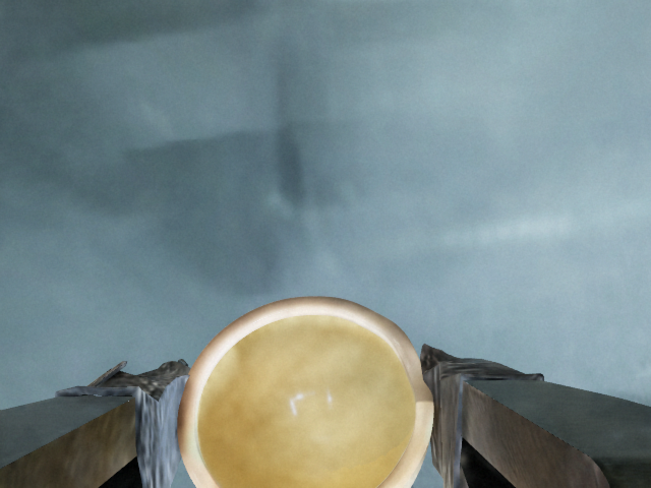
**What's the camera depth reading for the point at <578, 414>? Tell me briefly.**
About 8.8cm from the camera.

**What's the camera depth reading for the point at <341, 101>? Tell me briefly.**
About 17.4cm from the camera.

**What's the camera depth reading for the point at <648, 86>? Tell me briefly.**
About 17.2cm from the camera.

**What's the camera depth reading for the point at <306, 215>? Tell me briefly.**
About 18.5cm from the camera.

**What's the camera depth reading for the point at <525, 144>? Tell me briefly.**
About 17.8cm from the camera.

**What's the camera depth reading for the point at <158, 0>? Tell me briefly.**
About 16.7cm from the camera.

